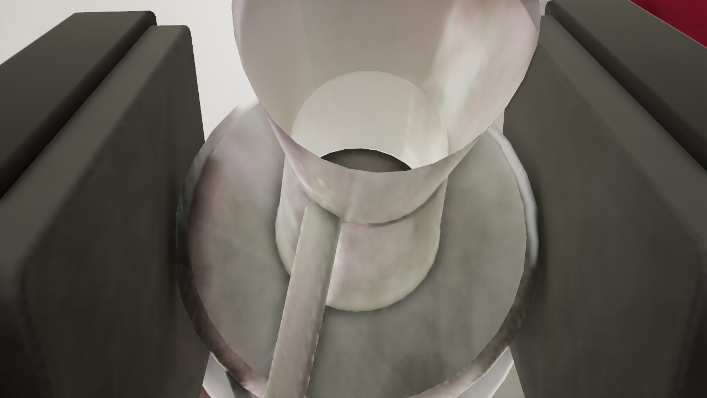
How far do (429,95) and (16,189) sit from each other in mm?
19

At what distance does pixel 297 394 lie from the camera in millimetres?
26

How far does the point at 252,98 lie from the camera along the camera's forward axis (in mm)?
53

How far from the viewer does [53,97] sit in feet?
0.137

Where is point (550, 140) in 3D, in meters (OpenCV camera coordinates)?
(0.013, -0.004, 0.049)

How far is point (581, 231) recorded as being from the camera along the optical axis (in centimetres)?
4.3

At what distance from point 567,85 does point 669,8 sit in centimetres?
10.2

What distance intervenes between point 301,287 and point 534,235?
2.8 centimetres

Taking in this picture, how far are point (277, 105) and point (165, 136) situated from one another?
0.090 feet

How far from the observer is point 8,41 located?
16.4 cm

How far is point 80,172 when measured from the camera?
0.035 metres

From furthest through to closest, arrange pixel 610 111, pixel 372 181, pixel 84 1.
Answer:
pixel 84 1 → pixel 610 111 → pixel 372 181

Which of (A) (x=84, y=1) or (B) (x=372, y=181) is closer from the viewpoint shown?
(B) (x=372, y=181)

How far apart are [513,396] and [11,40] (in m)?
0.134

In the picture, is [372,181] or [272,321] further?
[272,321]

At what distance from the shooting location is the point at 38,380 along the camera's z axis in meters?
0.030

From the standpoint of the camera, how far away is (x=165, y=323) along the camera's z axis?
49 mm

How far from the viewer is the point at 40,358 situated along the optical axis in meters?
0.030

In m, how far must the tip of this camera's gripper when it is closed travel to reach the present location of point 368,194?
0.044

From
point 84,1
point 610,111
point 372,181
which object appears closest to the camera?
point 372,181

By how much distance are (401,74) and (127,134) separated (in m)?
0.019

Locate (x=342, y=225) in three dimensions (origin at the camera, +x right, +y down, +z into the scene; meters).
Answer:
(0.000, 0.001, 0.029)

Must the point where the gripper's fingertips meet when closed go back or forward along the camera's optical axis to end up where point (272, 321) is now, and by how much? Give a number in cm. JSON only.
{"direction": "back", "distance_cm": 1.8}

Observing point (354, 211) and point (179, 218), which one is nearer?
point (354, 211)

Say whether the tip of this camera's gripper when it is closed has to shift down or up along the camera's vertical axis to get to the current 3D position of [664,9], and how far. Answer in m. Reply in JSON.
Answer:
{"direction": "up", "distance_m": 0.031}

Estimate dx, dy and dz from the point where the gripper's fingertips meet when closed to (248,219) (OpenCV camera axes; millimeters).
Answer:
(-7, 4, -16)

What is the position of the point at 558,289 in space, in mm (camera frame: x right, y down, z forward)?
(13, 6, 48)
